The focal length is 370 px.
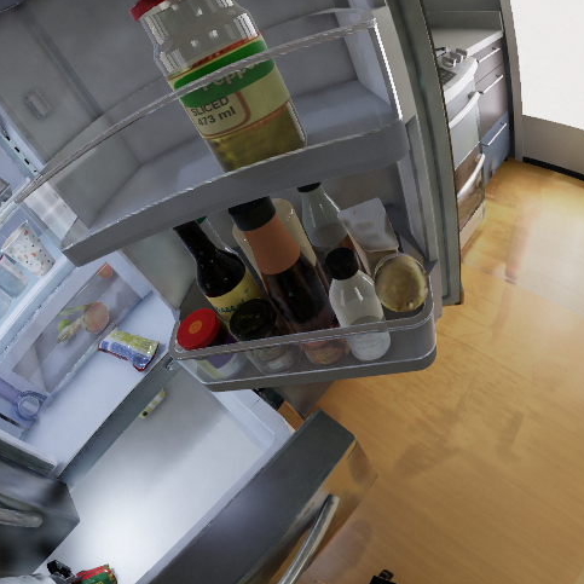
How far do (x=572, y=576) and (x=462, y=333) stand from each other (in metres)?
1.049

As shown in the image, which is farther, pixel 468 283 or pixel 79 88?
pixel 468 283

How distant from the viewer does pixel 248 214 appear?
30.5cm

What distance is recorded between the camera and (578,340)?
46.38 inches

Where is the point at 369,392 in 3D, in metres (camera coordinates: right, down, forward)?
(0.312, 0.396, 1.399)

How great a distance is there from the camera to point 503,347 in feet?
4.264

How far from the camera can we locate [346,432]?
0.480 m

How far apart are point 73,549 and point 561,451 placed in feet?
5.080

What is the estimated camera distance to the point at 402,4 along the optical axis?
0.800ft

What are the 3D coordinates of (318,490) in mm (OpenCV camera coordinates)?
(37, 263, 437)

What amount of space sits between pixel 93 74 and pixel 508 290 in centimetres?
166.0

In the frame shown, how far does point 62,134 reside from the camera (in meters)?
0.344

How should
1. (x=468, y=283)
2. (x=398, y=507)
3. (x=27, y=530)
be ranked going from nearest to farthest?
1. (x=27, y=530)
2. (x=398, y=507)
3. (x=468, y=283)

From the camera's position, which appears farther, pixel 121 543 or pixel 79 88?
pixel 121 543

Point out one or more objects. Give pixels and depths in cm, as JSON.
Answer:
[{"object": "mustard jar", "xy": [404, 277], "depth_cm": 34.9}, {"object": "black capped clear bottle", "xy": [356, 300], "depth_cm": 36.4}, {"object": "egg carton", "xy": [3, 189], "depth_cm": 66.5}, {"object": "dark sauce bottle", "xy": [287, 264], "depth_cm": 34.7}]

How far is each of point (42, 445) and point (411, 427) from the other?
1189 mm

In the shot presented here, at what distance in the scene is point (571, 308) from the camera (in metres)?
1.278

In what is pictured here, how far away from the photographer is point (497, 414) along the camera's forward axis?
1.139 metres
